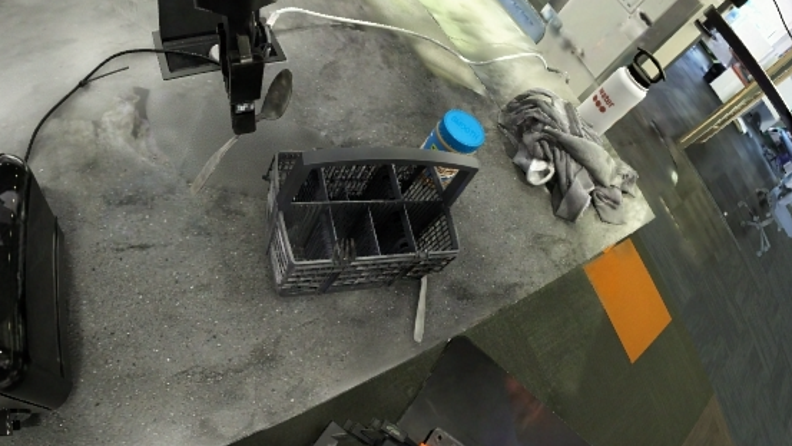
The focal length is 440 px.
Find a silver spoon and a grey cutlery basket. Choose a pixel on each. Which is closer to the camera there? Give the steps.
Silver spoon: pixel (284, 79), depth: about 39.1 cm
Grey cutlery basket: pixel (380, 212), depth: about 56.2 cm
Depths: 39.1 < 56.2
Closer to the camera: silver spoon
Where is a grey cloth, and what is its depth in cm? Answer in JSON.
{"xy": [550, 155], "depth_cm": 82.5}
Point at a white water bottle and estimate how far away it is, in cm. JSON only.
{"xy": [615, 98], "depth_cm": 88.5}
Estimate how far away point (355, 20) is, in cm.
84.4
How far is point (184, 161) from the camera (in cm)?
57.8
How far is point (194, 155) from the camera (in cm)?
58.8
